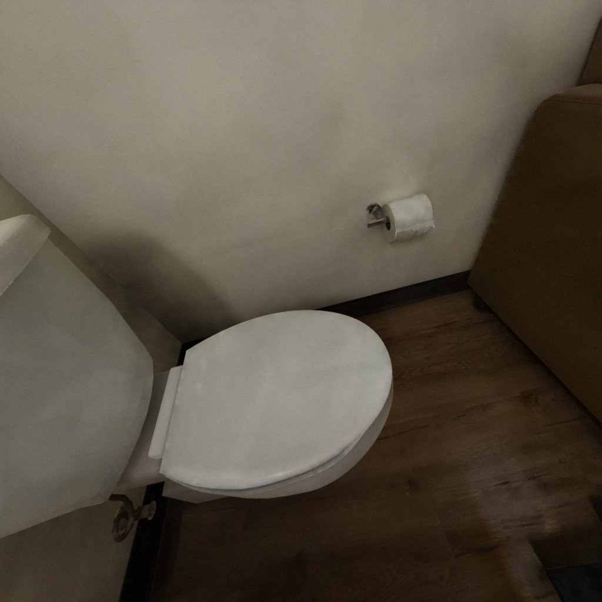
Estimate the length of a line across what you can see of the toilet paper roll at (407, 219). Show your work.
Physical size ≈ 11.6 cm
Opposite edges: (402, 198), (412, 237)
Size in the image = √((412 − 402)² + (237 − 198)²) = 40 px
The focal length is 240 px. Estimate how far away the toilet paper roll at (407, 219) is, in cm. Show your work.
Distance = focal length × physical size ÷ size in the image = 240 × 11.6 ÷ 40 = 69.6 cm
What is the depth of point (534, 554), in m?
0.557
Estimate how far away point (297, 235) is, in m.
0.785
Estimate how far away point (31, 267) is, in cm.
39.3
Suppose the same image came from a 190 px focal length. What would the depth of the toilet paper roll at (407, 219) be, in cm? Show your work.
Distance = focal length × physical size ÷ size in the image = 190 × 11.6 ÷ 40 = 55.1 cm
